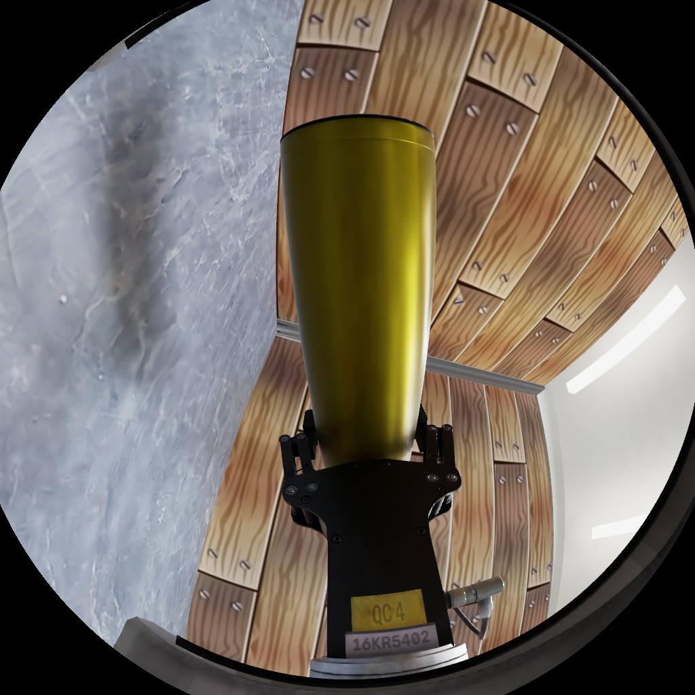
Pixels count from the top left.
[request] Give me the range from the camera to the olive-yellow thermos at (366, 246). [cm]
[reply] around 8.2cm
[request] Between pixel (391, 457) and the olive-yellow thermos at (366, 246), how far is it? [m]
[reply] around 0.114m
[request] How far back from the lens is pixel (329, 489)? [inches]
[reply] around 4.5in
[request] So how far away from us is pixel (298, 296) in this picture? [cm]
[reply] around 10.7cm
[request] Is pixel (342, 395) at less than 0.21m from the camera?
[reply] yep
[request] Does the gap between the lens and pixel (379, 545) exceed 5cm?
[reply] yep
